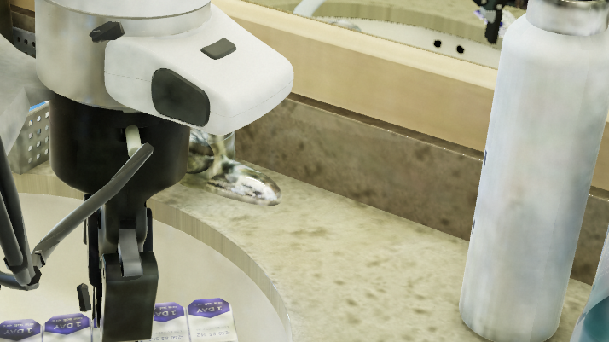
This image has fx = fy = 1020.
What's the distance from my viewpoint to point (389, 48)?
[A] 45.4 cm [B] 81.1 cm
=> [B]
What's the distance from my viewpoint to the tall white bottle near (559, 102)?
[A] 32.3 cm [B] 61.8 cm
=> [B]
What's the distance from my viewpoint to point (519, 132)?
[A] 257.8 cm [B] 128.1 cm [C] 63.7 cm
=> [C]
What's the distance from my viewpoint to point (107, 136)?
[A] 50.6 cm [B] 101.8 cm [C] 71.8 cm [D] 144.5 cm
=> [A]
